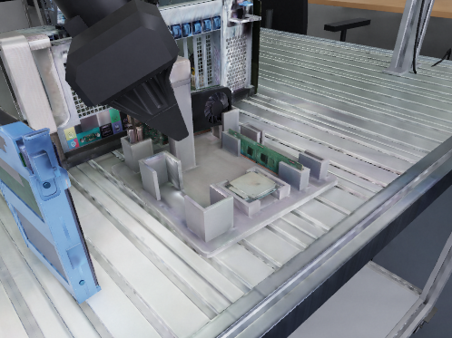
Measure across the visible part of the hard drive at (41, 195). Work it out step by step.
Physical size ≈ 17.3 cm
Endpoints: (0, 106), (89, 298)
Size in the image = sqrt((89 - 0)^2 + (298 - 106)^2) = 212 px
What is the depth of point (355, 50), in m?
0.93
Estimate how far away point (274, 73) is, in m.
0.81
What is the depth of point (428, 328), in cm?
120.3
